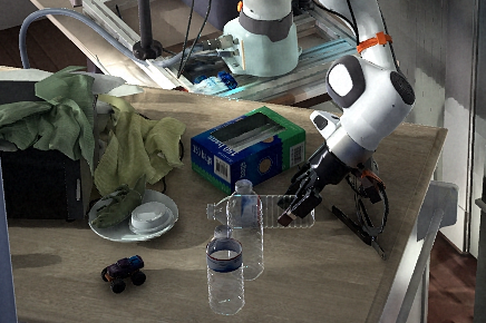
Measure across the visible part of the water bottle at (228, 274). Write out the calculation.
True size ≈ 6.2 cm
Edges: (207, 275), (242, 274)
Apparent size = sqrt((242 - 207)^2 + (275 - 274)^2) = 35 px
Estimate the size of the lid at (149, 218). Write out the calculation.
True size ≈ 8.5 cm
Edges: (129, 225), (171, 211)
Apparent size = sqrt((171 - 129)^2 + (225 - 211)^2) = 44 px
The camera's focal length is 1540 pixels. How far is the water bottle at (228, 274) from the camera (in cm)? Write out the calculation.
Distance = focal length * true size / apparent size = 1540 * 6.2 / 35 = 272.8 cm
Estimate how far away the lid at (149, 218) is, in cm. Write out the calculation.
Distance = focal length * true size / apparent size = 1540 * 8.5 / 44 = 297.5 cm
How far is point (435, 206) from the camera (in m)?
3.165
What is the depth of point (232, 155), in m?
3.012
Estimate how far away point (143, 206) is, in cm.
297.0
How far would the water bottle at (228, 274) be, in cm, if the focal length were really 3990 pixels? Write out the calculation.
Distance = focal length * true size / apparent size = 3990 * 6.2 / 35 = 706.8 cm
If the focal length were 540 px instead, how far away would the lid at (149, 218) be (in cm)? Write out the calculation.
Distance = focal length * true size / apparent size = 540 * 8.5 / 44 = 104.3 cm
